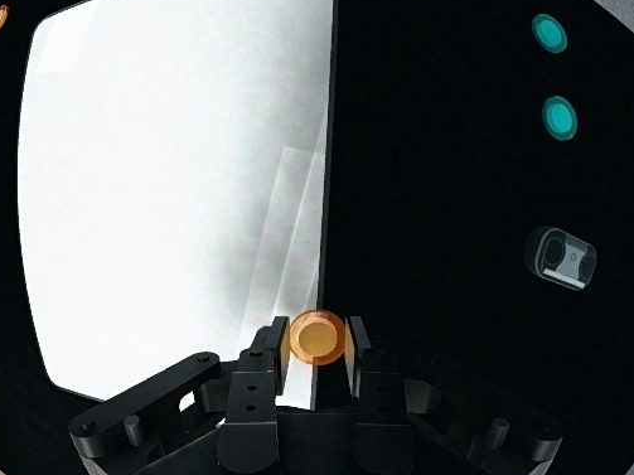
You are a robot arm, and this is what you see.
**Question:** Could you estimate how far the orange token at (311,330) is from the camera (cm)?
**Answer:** The camera sees the orange token at (311,330) at a depth of 14.8 centimeters.

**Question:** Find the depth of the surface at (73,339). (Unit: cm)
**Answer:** The photo places the surface at (73,339) at a depth of 18.6 centimeters.

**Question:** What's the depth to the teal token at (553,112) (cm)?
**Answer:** The teal token at (553,112) lies at roughly 15.7 centimeters from the camera.

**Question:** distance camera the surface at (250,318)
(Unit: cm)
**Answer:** Measured from the camera, the surface at (250,318) is 17.9 centimeters away.

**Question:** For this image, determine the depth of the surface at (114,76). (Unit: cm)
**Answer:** The surface at (114,76) is at a depth of 15.9 centimeters.

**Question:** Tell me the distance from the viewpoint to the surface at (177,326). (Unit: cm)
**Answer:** Looking through the camera, the surface at (177,326) is about 18.1 centimeters away.

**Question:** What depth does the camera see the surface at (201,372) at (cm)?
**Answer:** The z-distance from the camera to the surface at (201,372) is 9.4 centimeters.

